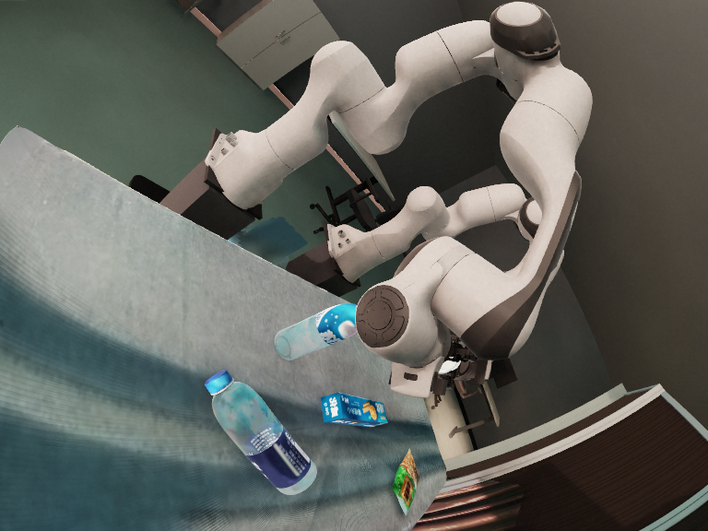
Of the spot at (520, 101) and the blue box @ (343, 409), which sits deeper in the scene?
blue box @ (343, 409)
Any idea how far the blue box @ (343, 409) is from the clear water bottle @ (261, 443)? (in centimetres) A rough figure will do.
24
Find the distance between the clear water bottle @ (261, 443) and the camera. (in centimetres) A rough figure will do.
32
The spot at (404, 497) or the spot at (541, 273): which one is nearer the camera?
spot at (541, 273)
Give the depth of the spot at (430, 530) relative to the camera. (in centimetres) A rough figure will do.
88
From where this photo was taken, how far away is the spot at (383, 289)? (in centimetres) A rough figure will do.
33
